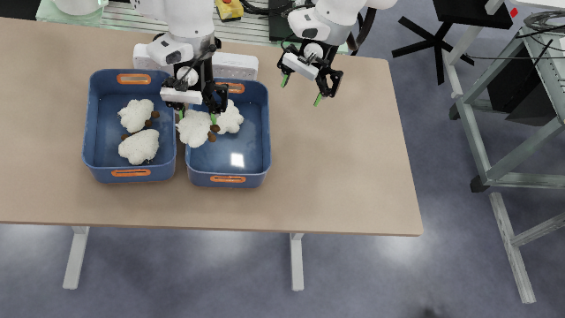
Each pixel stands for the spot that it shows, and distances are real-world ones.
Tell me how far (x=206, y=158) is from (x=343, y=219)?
37.8cm

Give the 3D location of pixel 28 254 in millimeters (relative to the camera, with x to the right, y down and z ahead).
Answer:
(-1027, 388, 1690)

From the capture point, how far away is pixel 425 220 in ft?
6.967

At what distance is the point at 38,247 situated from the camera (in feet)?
5.611

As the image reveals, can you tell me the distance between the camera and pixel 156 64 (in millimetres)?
1129

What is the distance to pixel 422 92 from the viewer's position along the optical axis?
8.463ft

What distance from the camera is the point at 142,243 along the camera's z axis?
1.798 meters

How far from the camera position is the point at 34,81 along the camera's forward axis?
42.60 inches

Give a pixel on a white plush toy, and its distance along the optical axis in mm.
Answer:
(196, 124), 907 mm

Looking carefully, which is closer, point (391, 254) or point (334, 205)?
point (334, 205)

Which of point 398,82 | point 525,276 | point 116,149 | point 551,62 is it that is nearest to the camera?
point 116,149

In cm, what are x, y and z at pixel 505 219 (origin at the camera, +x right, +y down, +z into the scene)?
(114.4, 31.0, 214.2)

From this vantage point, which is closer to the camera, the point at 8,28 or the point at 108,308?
the point at 8,28

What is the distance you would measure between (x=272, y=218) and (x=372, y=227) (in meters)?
0.257

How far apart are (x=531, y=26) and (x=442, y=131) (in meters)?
0.780

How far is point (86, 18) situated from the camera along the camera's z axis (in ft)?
4.570

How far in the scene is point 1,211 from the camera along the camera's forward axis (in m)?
0.906

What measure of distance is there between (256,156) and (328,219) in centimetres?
24.4
